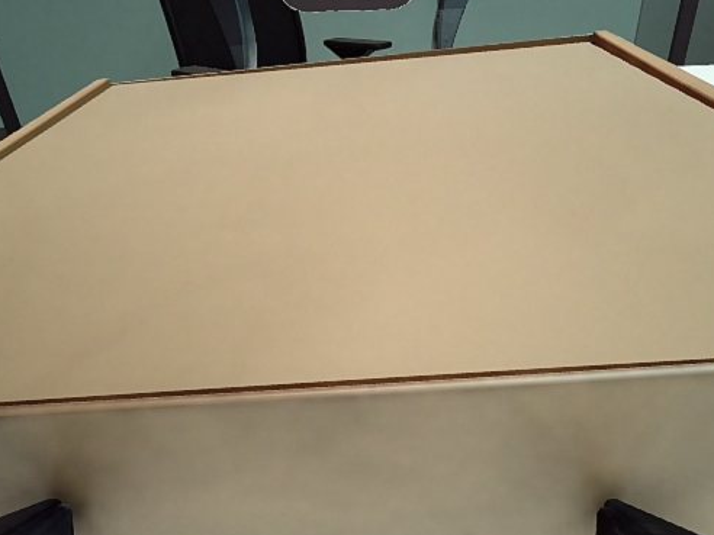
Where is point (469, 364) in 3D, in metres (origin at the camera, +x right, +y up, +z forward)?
(0.014, -0.012, 0.069)

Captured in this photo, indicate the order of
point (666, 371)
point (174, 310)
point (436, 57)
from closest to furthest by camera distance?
1. point (666, 371)
2. point (174, 310)
3. point (436, 57)

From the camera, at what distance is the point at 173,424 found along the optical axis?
0.07m

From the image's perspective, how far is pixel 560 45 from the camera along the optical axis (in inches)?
8.44

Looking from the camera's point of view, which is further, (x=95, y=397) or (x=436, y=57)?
(x=436, y=57)

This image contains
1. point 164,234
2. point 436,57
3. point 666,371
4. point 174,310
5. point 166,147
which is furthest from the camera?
point 436,57

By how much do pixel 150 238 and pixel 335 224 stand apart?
36mm

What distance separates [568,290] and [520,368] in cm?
1.9

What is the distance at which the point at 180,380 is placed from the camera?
7.1 cm

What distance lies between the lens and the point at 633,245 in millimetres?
88

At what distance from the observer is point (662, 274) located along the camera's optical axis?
8.1 cm

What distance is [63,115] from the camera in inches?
7.70

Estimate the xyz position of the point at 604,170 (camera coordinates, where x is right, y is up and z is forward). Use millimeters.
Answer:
(51, 20, 113)

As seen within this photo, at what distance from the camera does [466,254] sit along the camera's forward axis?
0.09 m

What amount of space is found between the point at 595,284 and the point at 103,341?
0.07m

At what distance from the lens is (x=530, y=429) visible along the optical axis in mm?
69

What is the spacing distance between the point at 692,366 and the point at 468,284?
0.03 m

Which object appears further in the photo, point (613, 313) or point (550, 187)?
point (550, 187)

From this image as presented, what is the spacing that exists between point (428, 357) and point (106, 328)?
0.159 feet

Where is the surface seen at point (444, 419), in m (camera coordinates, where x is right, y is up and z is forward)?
(0.011, -0.019, 0.068)

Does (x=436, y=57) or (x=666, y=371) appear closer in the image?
(x=666, y=371)

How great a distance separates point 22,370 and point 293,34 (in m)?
1.93

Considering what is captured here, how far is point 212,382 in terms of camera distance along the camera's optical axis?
0.232 feet
